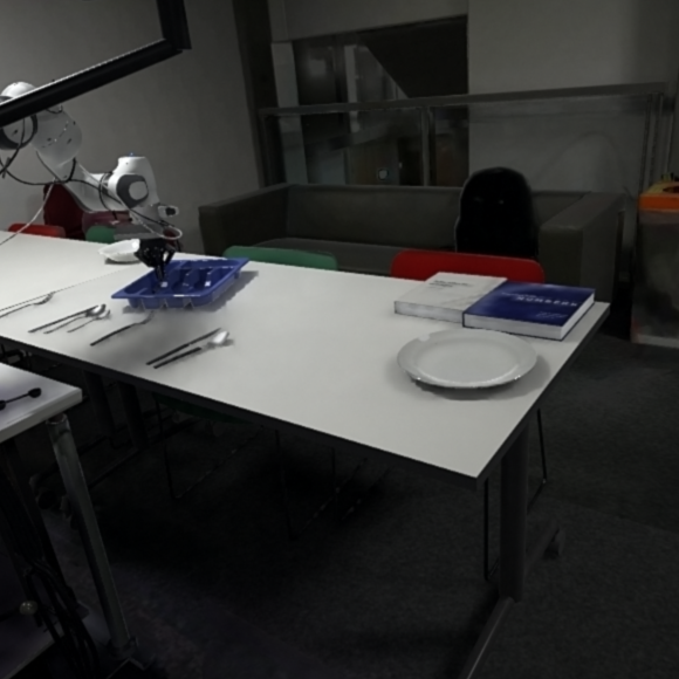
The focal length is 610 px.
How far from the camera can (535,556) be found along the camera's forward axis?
1500 mm

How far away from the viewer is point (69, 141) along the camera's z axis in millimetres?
1410

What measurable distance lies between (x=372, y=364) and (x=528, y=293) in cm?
44.2

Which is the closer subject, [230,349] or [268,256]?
[230,349]

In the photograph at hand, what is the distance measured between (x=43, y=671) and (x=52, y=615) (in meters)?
0.211

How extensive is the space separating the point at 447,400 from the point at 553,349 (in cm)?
29.0

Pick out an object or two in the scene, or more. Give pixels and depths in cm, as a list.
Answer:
- blue cutlery tray (203, 275): 183.3 cm
- blue book (537, 304): 132.6 cm
- white book (448, 295): 144.0 cm
- white plate (487, 354): 119.2 cm

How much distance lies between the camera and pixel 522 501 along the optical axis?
50.25 inches

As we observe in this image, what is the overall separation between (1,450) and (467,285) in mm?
1068

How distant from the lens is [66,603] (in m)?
1.127

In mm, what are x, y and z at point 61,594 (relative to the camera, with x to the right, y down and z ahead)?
(-509, 467, 1127)

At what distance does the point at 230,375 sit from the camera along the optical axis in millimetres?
1229

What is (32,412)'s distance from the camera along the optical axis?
1113 mm

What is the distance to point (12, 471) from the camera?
119.8cm

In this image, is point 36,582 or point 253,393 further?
point 36,582

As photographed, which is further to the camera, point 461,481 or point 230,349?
point 230,349

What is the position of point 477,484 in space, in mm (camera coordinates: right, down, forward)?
(193, 203, 852)

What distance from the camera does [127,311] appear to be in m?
1.655
